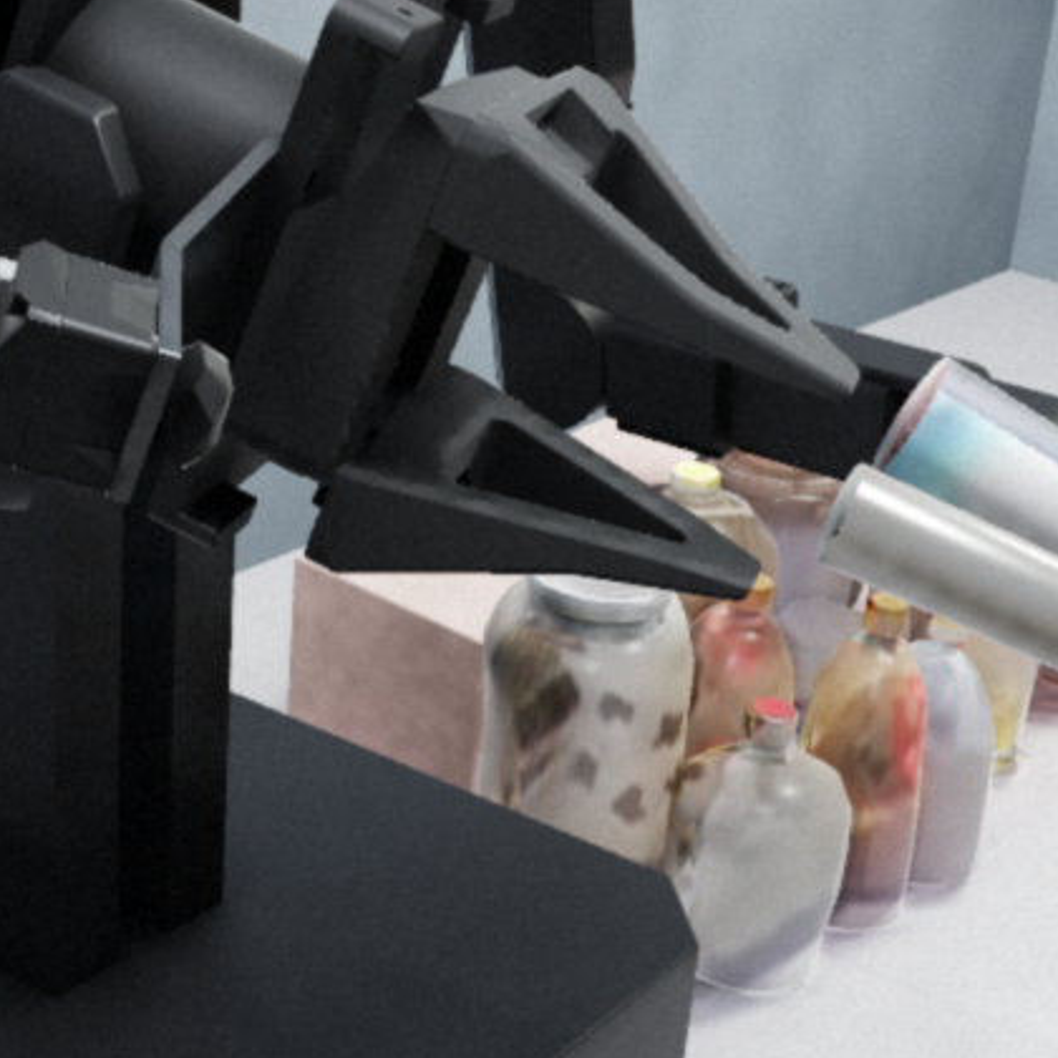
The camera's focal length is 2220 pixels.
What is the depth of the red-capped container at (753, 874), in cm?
187.8
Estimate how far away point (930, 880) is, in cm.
206.7
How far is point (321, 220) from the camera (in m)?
0.368
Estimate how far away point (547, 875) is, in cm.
152.1
